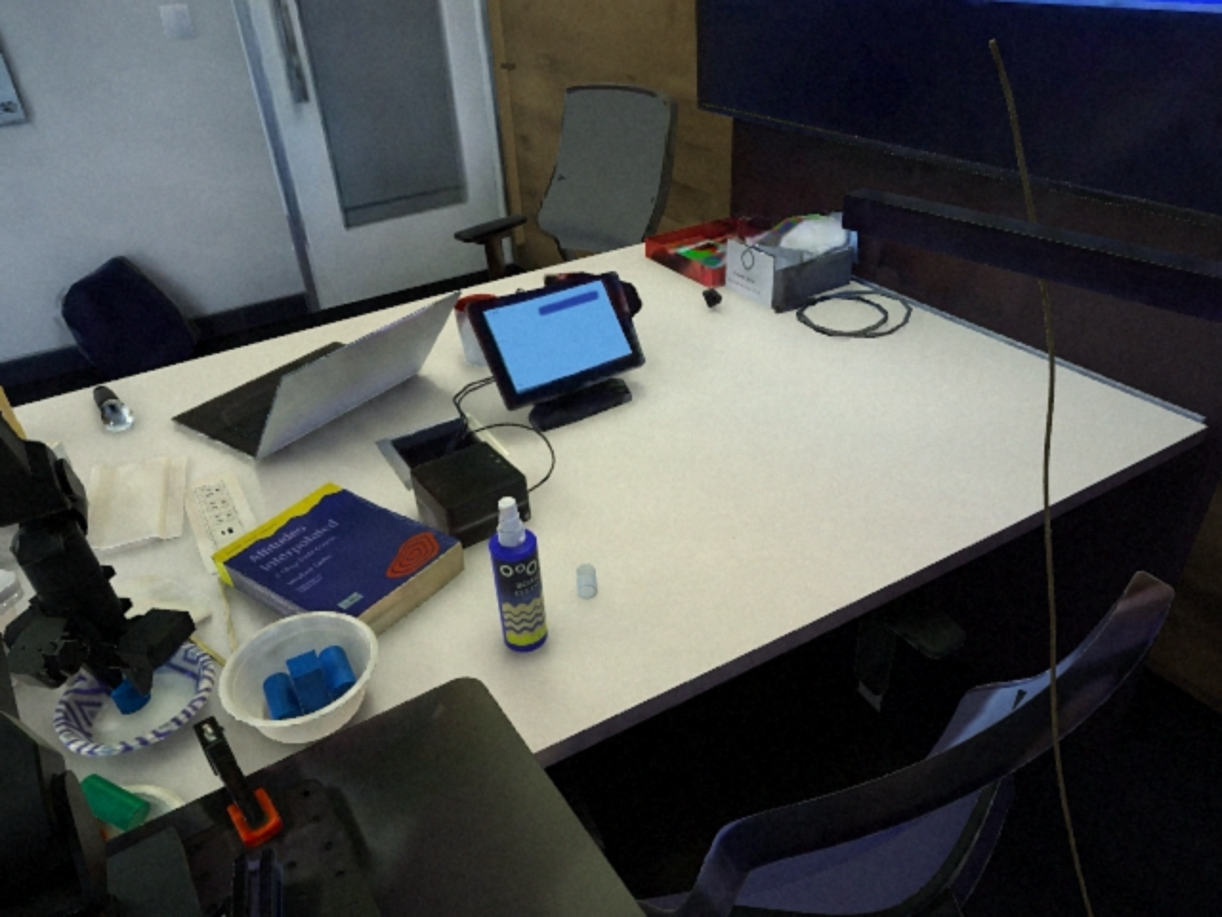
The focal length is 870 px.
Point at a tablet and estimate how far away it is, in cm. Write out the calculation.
Pixel: (558, 356)
Edge pixels: (540, 288), (581, 420)
Size in the image = sqrt((581 - 540)^2 + (420 - 288)^2) = 138 px
Actual size: about 21.8 cm
Distance from the camera = focal length * actual size / size in the image = 870 * 21.8 / 138 = 137.4 cm
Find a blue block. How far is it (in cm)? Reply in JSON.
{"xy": [304, 665], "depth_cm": 86.8}
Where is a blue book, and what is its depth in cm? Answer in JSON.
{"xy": [359, 558], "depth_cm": 104.0}
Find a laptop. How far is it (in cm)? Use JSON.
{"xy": [354, 379], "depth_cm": 133.9}
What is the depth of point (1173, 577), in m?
1.456
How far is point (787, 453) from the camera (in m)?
1.275
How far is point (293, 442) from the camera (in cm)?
136.7
